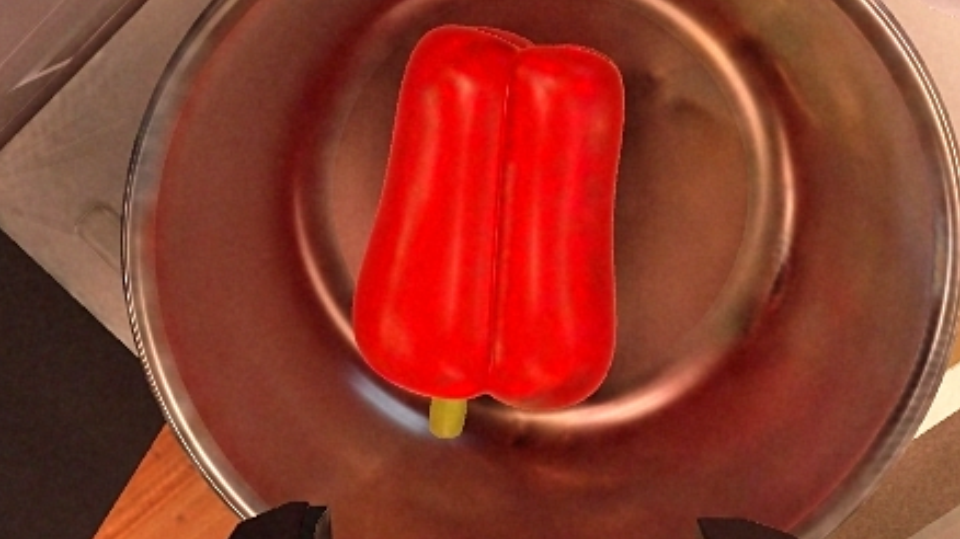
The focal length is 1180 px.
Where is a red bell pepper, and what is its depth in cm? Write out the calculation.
Location: (500, 169)
Opposite edges: (481, 394), (495, 28)
Size in pixels = √((495 − 481)² + (394 − 28)²) = 366 px
Real size ≈ 5.4 cm
Depth = focal length × real size ÷ size in pixels = 1180 × 5.4 ÷ 366 = 17.4 cm
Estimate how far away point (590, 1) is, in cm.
19.3
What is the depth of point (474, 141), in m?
0.169
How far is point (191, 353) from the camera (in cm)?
17.9
